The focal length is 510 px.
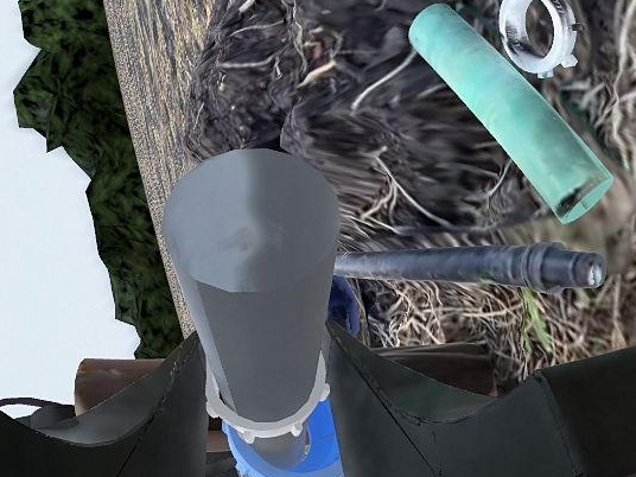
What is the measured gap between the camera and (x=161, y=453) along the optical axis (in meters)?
0.08

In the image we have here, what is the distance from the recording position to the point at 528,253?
0.20 metres

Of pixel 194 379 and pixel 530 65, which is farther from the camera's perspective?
pixel 530 65

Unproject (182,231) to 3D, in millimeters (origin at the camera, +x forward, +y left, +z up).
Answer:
(84, 23, 1)

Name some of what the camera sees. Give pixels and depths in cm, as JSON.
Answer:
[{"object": "grey pipe", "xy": [284, 240], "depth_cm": 10.2}, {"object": "thin dark pipe", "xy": [563, 267], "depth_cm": 18.1}, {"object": "white grip ring", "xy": [272, 431], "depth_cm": 12.8}]

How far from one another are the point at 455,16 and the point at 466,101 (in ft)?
0.14

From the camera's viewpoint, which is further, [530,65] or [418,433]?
[530,65]

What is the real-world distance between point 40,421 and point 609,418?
0.41m

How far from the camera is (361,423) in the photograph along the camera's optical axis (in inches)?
3.90

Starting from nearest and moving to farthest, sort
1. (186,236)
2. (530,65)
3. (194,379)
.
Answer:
(186,236), (194,379), (530,65)

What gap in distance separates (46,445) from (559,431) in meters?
0.04

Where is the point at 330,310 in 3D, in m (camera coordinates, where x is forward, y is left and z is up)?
(0.405, -0.010, -0.057)

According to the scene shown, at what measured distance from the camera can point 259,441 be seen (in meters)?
0.15

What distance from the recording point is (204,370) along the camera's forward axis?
0.13 m

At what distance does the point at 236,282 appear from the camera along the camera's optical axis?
115 millimetres

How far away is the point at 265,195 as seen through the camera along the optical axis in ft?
0.30

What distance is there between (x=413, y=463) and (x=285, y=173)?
5.0 centimetres

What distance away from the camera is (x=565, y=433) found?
32mm
